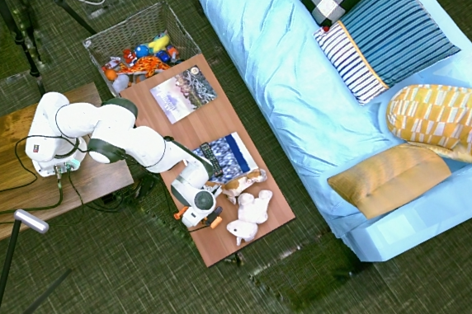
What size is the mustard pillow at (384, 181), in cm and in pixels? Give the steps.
Physical span ≈ 45.2 cm
Opposite edges: (346, 201), (438, 155)
Span in the image = √((438 − 346)² + (201 − 155)²) = 103 px
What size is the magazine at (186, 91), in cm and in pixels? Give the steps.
Physical span ≈ 25.4 cm
Opposite edges: (161, 107), (206, 79)
Span in the image = √((206 − 161)² + (107 − 79)²) = 53 px
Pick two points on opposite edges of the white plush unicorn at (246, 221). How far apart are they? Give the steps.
Physical span ≈ 21.6 cm
Opposite edges: (238, 245), (256, 197)
Span in the image = √((256 − 238)² + (245 − 197)²) = 51 px
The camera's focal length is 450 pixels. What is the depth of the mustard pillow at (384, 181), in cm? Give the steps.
Depth = focal length × physical span / span in the image = 450 × 45.2 / 103 = 197.5 cm
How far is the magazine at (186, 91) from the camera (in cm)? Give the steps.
Depth = focal length × physical span / span in the image = 450 × 25.4 / 53 = 215.7 cm
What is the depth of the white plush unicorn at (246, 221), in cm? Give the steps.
Depth = focal length × physical span / span in the image = 450 × 21.6 / 51 = 190.6 cm
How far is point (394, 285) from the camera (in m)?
2.38
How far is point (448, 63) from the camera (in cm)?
210.3
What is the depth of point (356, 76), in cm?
215.9
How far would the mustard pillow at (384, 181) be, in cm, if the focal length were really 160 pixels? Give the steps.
Depth = focal length × physical span / span in the image = 160 × 45.2 / 103 = 70.2 cm
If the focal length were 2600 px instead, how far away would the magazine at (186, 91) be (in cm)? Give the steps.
Depth = focal length × physical span / span in the image = 2600 × 25.4 / 53 = 1246.0 cm
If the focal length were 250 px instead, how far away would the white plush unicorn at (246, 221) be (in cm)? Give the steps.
Depth = focal length × physical span / span in the image = 250 × 21.6 / 51 = 105.9 cm
